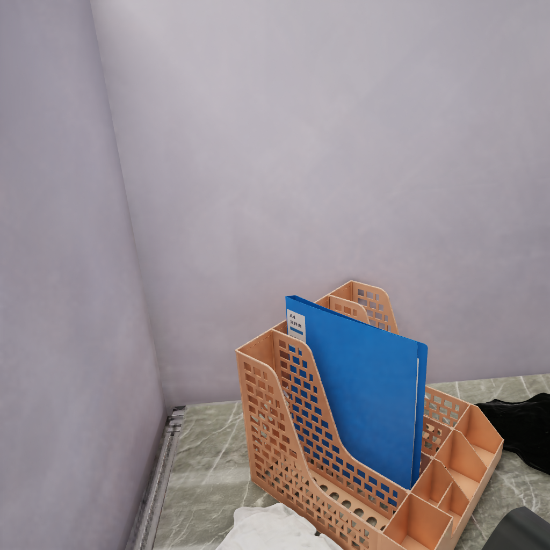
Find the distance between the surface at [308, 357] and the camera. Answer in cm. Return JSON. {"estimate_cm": 65.4}
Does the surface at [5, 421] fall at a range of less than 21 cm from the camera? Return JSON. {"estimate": false}
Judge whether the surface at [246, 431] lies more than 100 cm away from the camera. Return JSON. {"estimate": false}
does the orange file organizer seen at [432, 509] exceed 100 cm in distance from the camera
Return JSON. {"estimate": false}
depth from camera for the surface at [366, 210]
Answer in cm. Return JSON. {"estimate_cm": 81.2}
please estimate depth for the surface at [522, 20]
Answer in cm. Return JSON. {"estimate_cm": 70.2}
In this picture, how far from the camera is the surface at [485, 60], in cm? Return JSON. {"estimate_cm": 72.3}
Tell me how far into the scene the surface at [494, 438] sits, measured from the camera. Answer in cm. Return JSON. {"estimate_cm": 74.9}
